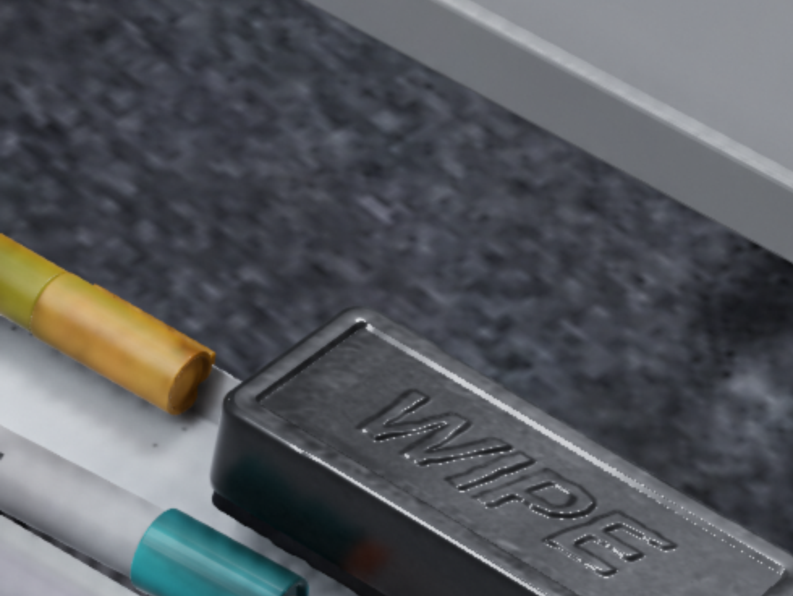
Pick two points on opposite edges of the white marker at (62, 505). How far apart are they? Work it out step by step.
Actual span ≈ 1.6 cm
Endpoints: (48, 534), (82, 468)
Span in pixels = √((82 - 48)² + (534 - 468)²) = 74 px
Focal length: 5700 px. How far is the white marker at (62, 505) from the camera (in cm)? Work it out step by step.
Distance = focal length · actual span / span in pixels = 5700 · 1.6 / 74 = 123.2 cm
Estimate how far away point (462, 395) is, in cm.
121.1
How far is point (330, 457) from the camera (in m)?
1.187
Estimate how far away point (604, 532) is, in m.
1.185
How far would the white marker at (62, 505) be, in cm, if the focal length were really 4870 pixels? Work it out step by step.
Distance = focal length · actual span / span in pixels = 4870 · 1.6 / 74 = 105.3 cm
